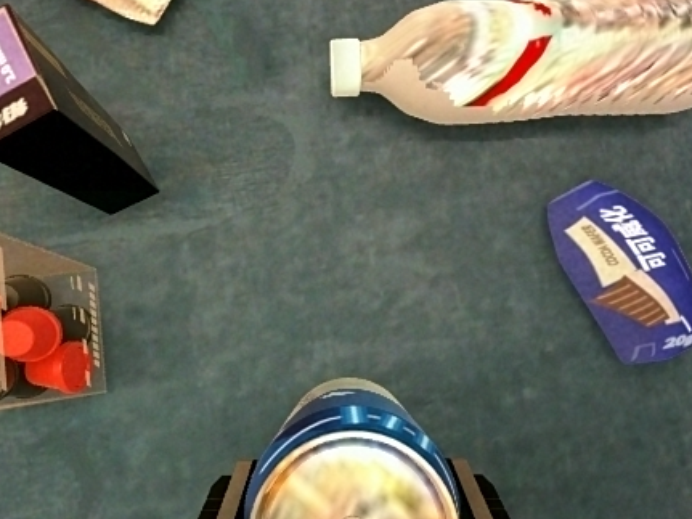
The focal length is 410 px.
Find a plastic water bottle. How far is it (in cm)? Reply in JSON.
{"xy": [492, 49], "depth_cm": 22.4}
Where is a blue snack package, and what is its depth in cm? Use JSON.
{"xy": [657, 277], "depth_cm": 25.3}
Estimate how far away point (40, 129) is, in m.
0.18
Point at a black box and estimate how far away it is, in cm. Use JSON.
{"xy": [15, 97], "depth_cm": 17.3}
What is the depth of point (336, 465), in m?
0.11
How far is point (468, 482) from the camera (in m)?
0.13
